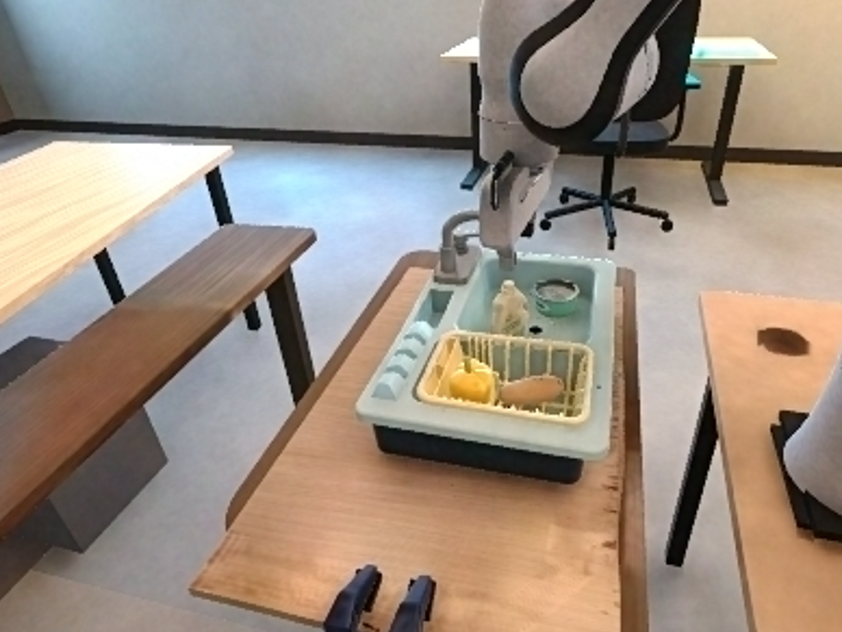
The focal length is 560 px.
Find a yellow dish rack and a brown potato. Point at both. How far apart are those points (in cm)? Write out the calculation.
Yellow dish rack: pixel (452, 350), depth: about 66.2 cm
Brown potato: pixel (530, 389), depth: about 63.4 cm
Gap across the image: about 9.9 cm
Depth gap = 66.2 - 63.4 = 2.8 cm
Straight-line distance = sqrt(gap across the image^2 + depth gap^2) = sqrt(9.9^2 + 2.8^2) = 10.3 cm
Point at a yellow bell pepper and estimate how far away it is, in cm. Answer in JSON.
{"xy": [478, 374], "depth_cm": 59.6}
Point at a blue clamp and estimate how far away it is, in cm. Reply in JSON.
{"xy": [350, 607], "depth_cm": 44.9}
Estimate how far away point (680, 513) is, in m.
1.168
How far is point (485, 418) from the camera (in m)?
0.571
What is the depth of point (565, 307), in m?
0.807
